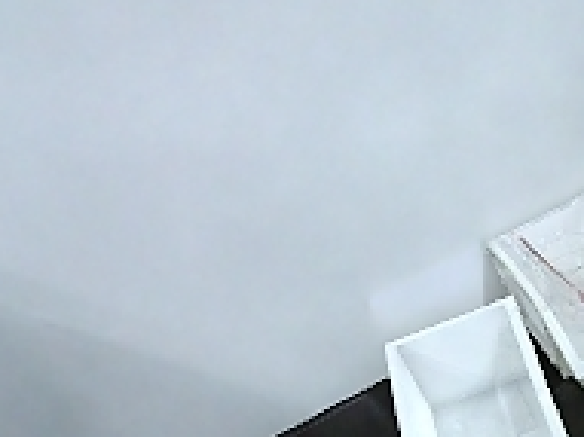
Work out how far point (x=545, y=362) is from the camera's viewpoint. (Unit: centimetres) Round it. 115
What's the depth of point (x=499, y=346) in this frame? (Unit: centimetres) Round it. 112
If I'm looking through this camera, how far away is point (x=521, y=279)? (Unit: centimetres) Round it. 111
